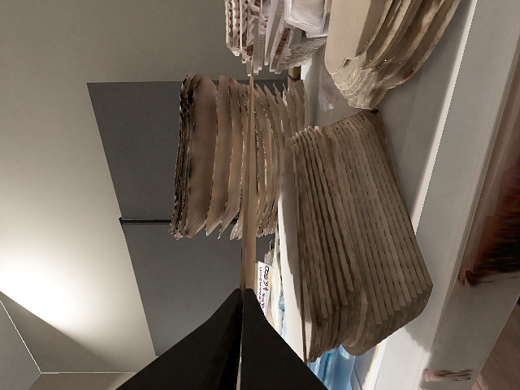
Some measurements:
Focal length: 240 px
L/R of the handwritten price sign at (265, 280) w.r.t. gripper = right
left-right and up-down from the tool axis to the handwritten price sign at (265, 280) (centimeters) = 1.8 right and 22.8 down
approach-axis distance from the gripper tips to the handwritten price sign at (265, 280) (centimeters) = 32.8
